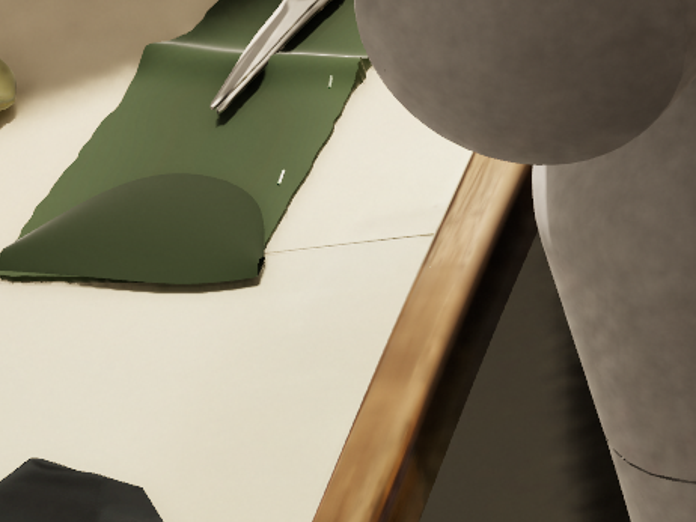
Verify: the spot at pixel (x=161, y=92) has smaller depth from the camera than the spot at pixel (x=631, y=349). Write 1 for yes and 0 for no.
0
I need the actual distance from the spot at pixel (x=631, y=349) to the spot at pixel (x=482, y=382), not the on-screen one. (Unit: m)
1.89 m
Quick one: depth of the spot at pixel (x=576, y=264)? (Unit: m)
1.63 m
